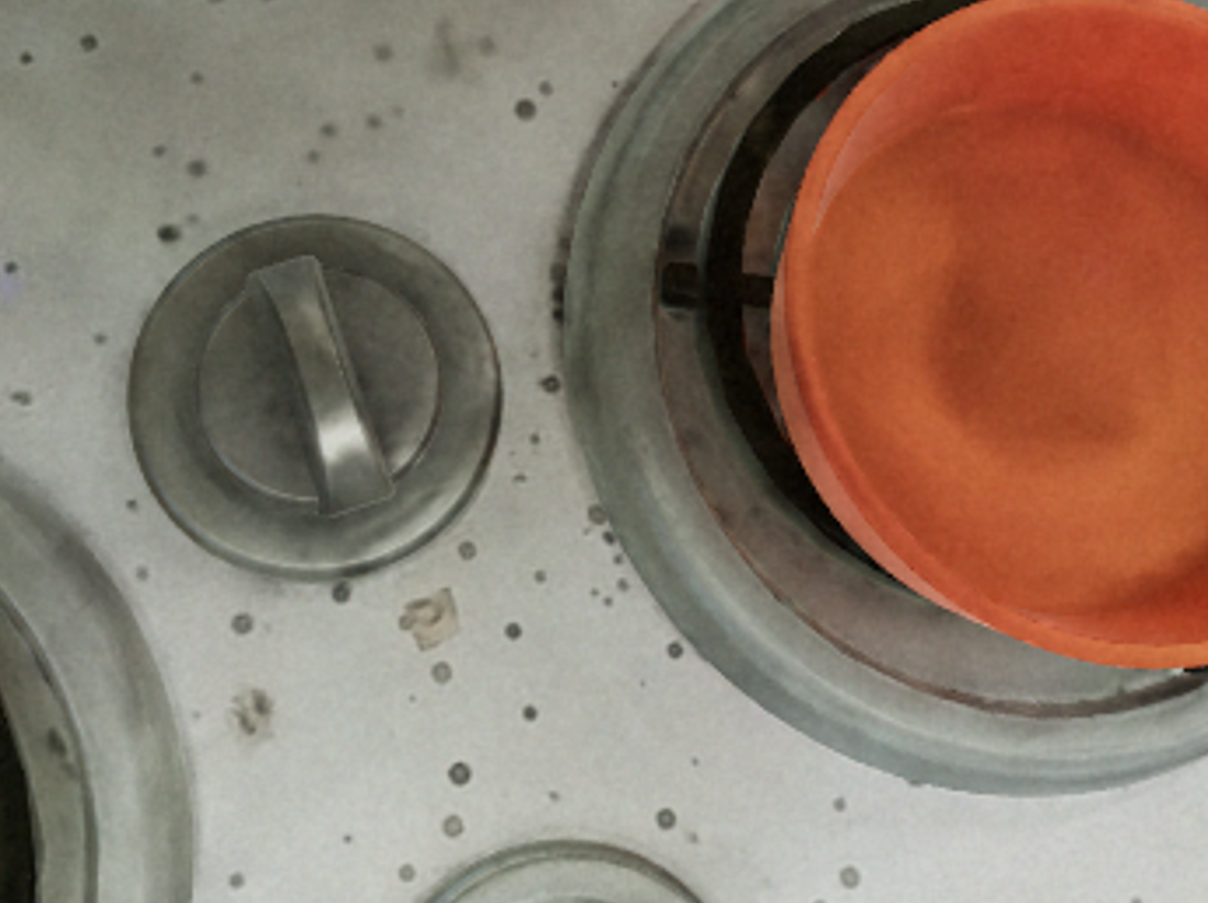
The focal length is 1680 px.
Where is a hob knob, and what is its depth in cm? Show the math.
Location: (288, 397)
Endpoints: (277, 510), (356, 273)
Size in the image = sqrt((356 - 277)^2 + (510 - 273)^2) = 250 px
Actual size ≈ 3.5 cm
Distance from the camera = focal length * actual size / size in the image = 1680 * 3.5 / 250 = 23.5 cm
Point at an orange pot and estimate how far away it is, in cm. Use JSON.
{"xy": [1125, 278], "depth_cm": 24.2}
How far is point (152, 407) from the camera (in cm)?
23.4
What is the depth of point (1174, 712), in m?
0.238
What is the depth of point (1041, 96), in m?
0.242
